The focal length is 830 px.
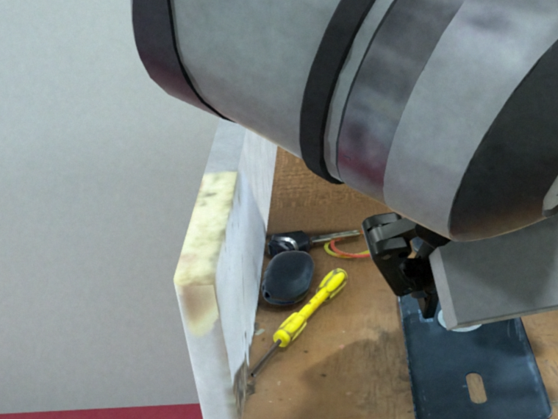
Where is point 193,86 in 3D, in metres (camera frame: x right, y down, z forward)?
(-0.032, -0.046, 0.312)

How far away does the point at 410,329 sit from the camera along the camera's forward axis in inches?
21.91

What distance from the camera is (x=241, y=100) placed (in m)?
0.30

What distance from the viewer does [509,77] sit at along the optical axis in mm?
244

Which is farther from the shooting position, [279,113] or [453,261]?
[453,261]

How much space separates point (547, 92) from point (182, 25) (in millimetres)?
127

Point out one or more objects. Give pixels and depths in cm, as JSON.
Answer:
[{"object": "yellow handled screwdriver", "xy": [297, 320], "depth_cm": 56.3}, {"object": "black oval case", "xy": [287, 272], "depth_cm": 61.0}]

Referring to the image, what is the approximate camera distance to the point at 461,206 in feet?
0.86

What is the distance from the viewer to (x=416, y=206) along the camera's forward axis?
275mm

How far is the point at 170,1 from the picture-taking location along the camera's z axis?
29.2cm

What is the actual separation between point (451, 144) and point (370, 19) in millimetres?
47

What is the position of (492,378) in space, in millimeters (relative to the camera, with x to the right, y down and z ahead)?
(131, 104, 505)

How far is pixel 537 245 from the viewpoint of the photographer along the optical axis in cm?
37.0

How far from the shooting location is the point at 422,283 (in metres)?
0.52

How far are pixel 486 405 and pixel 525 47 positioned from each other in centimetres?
29.5

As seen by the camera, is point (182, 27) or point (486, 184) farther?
point (182, 27)

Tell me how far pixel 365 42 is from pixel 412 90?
2.2cm

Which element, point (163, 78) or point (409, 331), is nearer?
point (163, 78)
